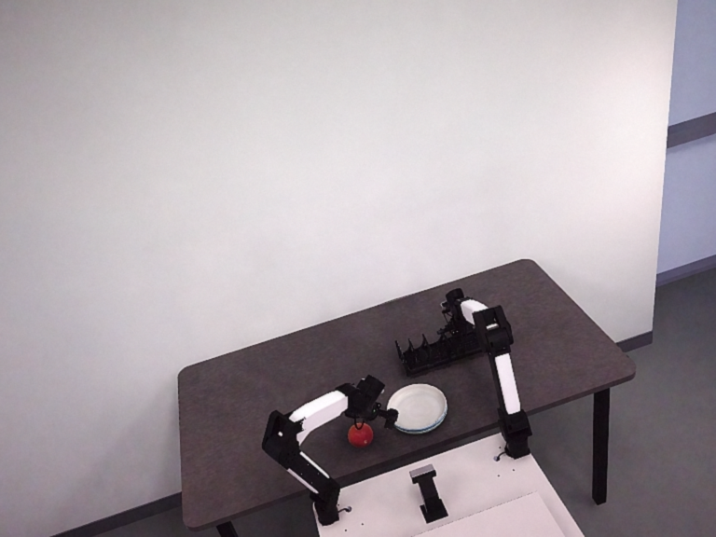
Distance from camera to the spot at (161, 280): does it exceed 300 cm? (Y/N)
N.
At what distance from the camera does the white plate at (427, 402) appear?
The white plate at (427, 402) sits about 216 cm away.
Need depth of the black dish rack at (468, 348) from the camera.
That's 231 cm.
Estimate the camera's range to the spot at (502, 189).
Somewhere near 257 cm.
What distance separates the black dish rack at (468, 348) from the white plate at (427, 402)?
I get 28 cm.
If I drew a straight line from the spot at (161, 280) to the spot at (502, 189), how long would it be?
Best guess: 136 cm.
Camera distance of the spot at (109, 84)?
About 200 cm.
